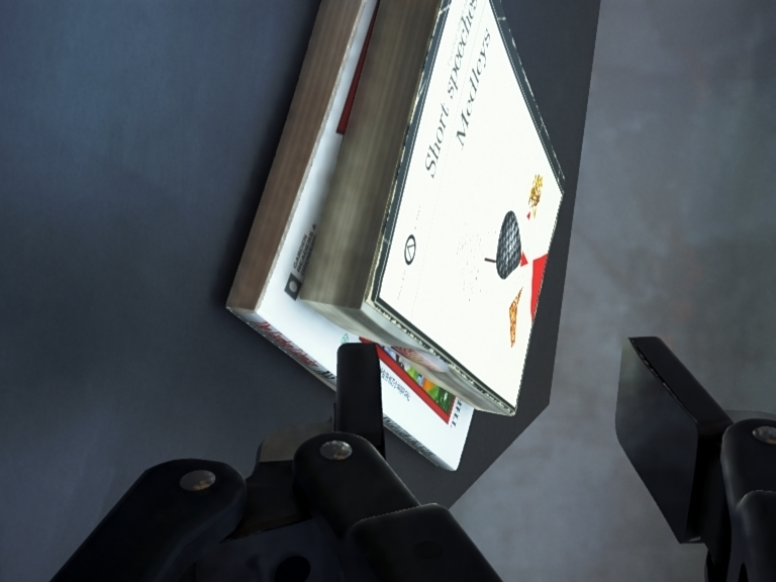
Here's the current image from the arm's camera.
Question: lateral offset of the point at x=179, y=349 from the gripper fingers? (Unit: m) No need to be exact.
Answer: About 0.06 meters left, I think.

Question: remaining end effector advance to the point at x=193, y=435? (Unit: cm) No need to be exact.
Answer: Looks like 2 centimeters.

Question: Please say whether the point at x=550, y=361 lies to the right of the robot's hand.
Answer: yep

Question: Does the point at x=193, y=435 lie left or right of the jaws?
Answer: From what I can see, left.

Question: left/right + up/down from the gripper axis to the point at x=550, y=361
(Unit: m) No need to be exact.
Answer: Shift 0.11 meters right and 0.17 meters down.

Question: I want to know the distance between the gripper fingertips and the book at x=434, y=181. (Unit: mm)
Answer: Close to 73 millimeters.

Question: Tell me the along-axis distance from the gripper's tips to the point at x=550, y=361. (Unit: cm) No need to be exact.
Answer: About 36 centimeters.

